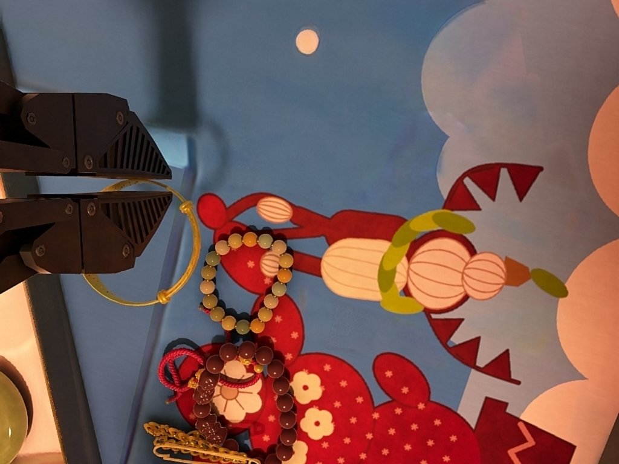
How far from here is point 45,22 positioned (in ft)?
0.82

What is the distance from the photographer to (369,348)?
0.26 meters

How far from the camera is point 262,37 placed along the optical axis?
9.57 inches

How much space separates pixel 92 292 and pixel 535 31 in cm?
31.6

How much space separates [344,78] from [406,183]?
0.239ft

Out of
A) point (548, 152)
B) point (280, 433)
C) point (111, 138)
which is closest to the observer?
point (111, 138)

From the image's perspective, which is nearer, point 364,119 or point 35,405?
point 364,119

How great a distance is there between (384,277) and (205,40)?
18.1cm

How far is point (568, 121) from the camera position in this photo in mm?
237

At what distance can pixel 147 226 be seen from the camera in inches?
6.84

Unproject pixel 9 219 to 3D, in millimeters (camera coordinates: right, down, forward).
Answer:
(-72, -3, 98)

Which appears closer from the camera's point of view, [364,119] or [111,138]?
[111,138]

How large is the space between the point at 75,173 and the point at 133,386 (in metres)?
0.19

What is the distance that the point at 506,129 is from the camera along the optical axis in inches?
9.43

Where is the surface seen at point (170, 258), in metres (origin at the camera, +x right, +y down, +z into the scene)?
(-0.090, 0.017, 0.263)

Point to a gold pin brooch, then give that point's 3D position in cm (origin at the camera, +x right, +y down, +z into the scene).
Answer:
[185,438], at (-8.3, 13.8, 27.1)

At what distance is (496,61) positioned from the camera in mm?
236

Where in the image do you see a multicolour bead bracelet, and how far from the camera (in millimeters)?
(273,302), 253 millimeters

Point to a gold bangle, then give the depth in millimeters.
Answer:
(98, 287), 196 millimeters

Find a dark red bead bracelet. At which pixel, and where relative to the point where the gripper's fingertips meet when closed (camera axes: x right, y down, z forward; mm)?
(207, 422), offset (15, 145, 63)

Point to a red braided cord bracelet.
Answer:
[194, 383]

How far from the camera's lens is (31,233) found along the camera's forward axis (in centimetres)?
11.2
